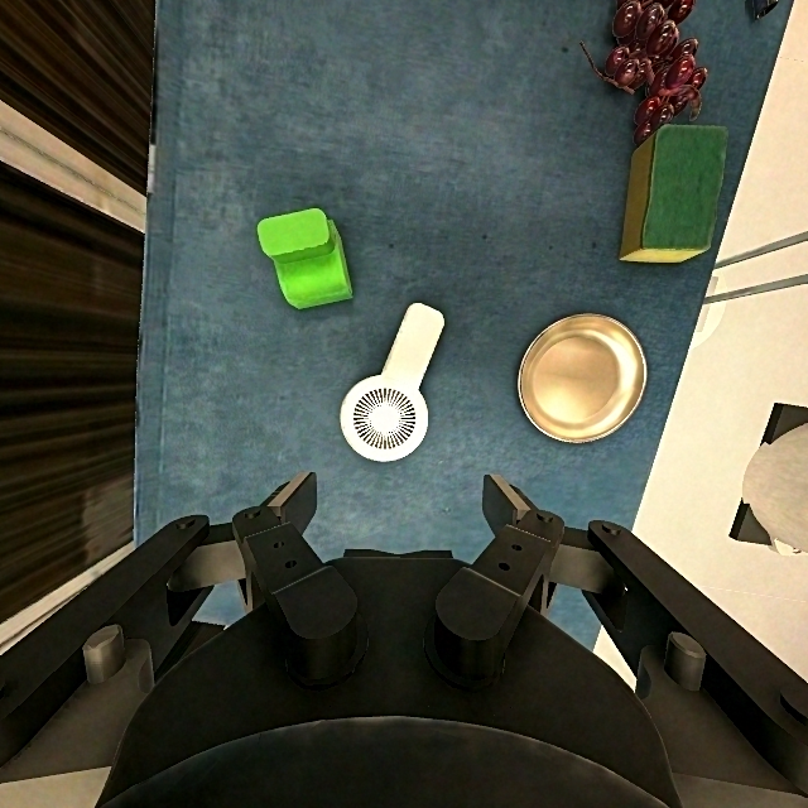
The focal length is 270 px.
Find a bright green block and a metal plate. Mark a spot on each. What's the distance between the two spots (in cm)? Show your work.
Bright green block: pixel (313, 267), depth ≈ 25.7 cm
Metal plate: pixel (578, 389), depth ≈ 31.0 cm
Difference in the image plane ≈ 30.5 cm
Depth difference = 31.0 − 25.7 = 5.3 cm
Total distance = √(difference in the image plane² + depth difference²) = √(30.5² + 5.3²) = 31.0 cm
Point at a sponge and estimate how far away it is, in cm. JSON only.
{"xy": [654, 213], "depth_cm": 25.9}
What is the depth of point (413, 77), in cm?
26.9
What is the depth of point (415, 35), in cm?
26.5
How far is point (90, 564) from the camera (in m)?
0.400
